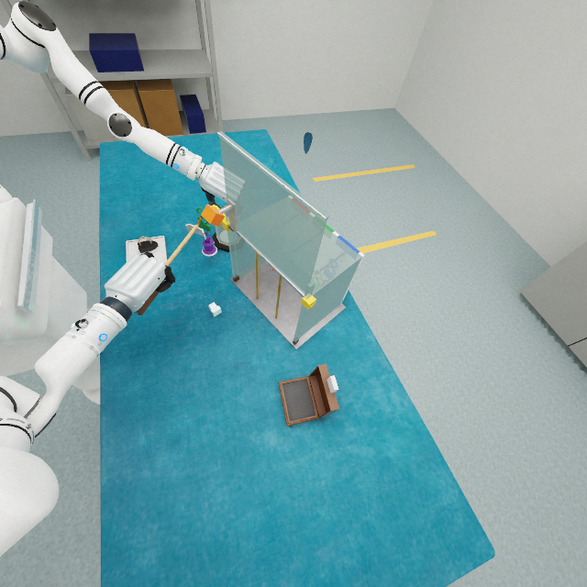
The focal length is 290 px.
<question>For a two-finger grasp, how wide is the case?</question>
<answer>Somewhere near 9.7 centimeters.</answer>
<question>What's the distance between the case at (298, 413) and the cabinet at (304, 246)?</question>
<answer>That's roughly 40.2 centimeters.</answer>
<question>Which of the case and the cabinet at (304, 246) is the camera farther from?</question>
<answer>The case, I'd say.</answer>
